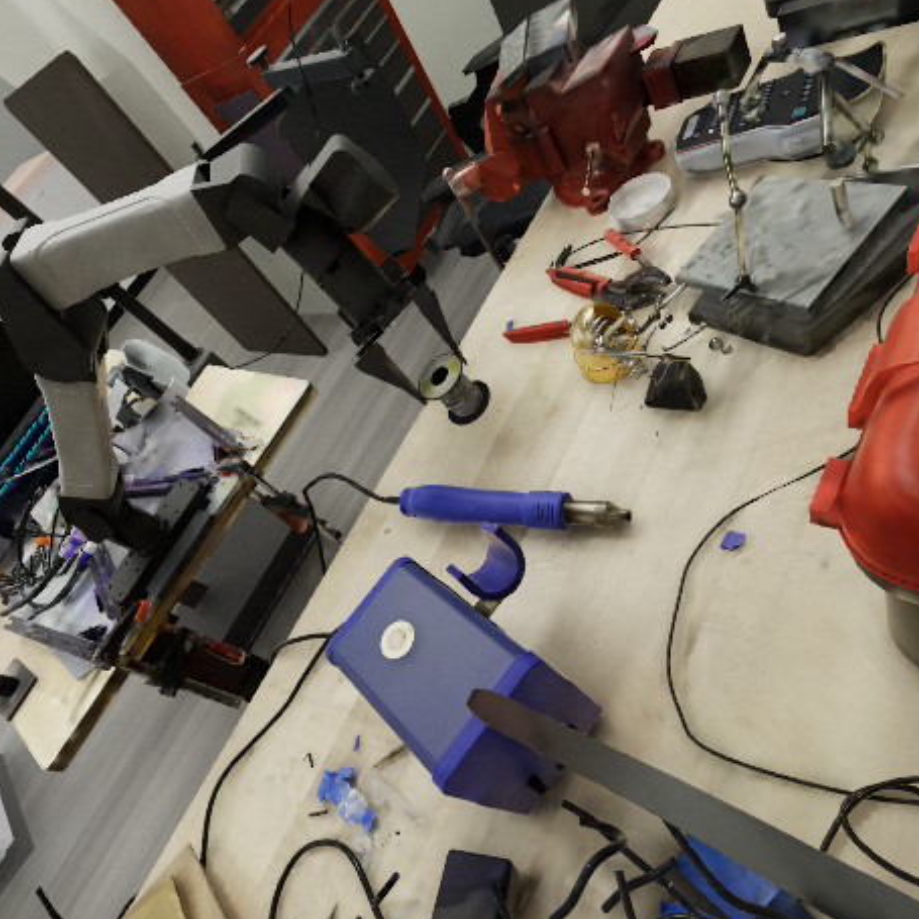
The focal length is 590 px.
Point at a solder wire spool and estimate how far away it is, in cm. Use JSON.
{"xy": [461, 394], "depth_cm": 61.0}
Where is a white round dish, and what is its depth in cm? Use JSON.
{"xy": [645, 205], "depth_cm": 72.8}
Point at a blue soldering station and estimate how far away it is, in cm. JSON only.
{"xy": [449, 649], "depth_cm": 38.7}
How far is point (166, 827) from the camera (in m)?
1.870
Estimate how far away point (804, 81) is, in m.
0.625
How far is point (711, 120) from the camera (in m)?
0.673
